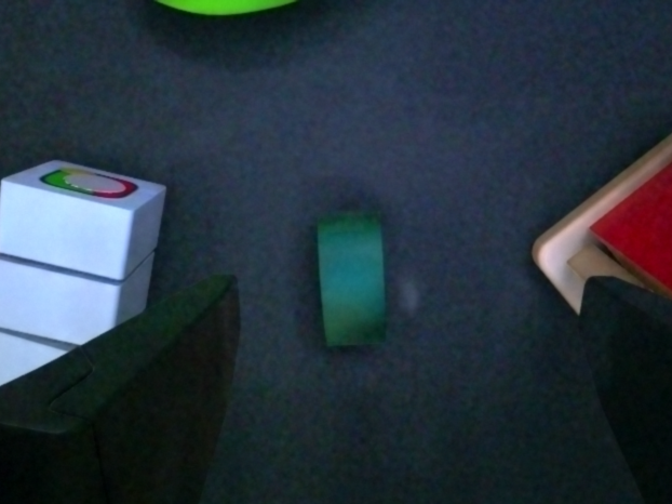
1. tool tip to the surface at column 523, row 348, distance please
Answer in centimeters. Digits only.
13.4
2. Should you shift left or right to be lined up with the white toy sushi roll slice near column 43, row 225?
left
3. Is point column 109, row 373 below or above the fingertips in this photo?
below
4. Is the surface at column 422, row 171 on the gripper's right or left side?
right
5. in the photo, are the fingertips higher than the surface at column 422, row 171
no
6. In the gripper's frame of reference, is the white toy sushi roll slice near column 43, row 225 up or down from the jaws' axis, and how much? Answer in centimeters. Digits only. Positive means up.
-1.5
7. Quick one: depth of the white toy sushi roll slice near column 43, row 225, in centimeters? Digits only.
18.6
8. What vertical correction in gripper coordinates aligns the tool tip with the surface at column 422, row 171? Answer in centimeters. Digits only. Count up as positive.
-1.1
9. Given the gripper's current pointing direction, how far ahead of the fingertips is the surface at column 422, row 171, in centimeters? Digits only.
11.0
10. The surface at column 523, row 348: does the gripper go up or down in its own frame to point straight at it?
down
